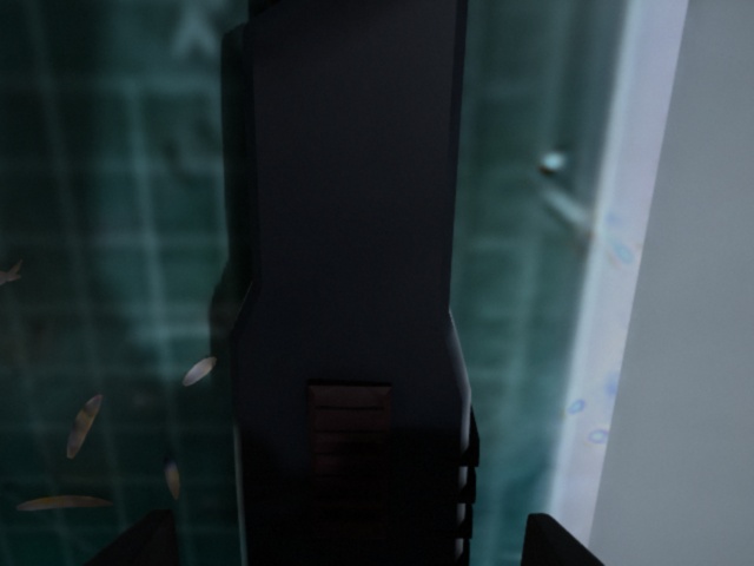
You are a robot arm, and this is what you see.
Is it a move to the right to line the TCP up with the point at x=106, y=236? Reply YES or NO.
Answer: NO
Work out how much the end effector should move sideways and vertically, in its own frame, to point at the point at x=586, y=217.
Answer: It's 3.8 cm right and 4.2 cm up in the gripper's frame.
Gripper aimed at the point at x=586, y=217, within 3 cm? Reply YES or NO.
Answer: NO
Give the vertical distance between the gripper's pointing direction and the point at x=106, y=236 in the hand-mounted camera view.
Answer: Just 3.8 cm up.
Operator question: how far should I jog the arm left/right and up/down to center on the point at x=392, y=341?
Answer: That's 0.6 cm right and 3.0 cm up.
